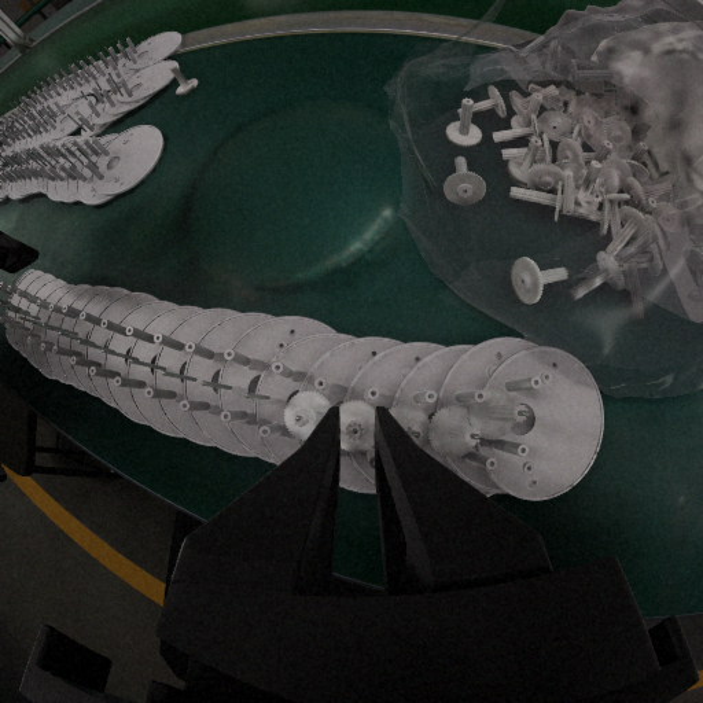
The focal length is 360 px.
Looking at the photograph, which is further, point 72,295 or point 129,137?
point 129,137

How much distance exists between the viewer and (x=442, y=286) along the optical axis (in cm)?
15.8

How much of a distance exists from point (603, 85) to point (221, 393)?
28.4 centimetres

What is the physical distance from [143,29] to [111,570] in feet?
4.964

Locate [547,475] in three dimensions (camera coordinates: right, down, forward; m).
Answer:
(0.083, 0.053, 0.130)

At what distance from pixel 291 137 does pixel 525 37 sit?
0.208 metres

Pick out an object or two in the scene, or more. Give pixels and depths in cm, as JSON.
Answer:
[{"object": "white gear", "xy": [467, 190], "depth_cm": 15.3}, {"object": "fitted gear", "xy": [453, 430], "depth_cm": 12.5}, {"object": "metal rail", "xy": [213, 36], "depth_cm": 23.2}, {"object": "disc", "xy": [302, 350], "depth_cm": 15.3}]

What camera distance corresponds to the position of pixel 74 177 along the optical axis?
0.207 meters

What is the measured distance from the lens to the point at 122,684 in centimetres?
82.7

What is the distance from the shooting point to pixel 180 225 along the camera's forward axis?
0.189 meters

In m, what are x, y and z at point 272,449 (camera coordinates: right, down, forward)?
(-0.034, 0.042, 0.146)

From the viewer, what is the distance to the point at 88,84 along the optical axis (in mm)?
249

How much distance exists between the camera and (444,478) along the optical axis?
67 millimetres

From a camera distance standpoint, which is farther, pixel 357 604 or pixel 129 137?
pixel 129 137

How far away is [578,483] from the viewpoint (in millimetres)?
132

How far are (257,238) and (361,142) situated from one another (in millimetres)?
81

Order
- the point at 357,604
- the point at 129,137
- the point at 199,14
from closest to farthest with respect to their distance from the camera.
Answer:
the point at 357,604 < the point at 129,137 < the point at 199,14

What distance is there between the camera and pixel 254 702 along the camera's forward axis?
51mm
